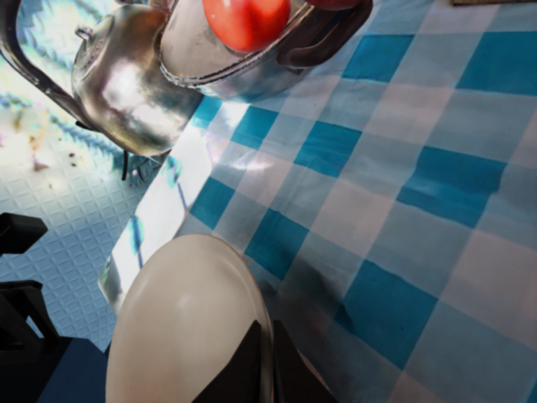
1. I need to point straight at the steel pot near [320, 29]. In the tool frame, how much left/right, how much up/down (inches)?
Right by 1.7 in / up by 6.5 in.
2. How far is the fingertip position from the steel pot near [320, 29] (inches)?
Approx. 9.2 in.
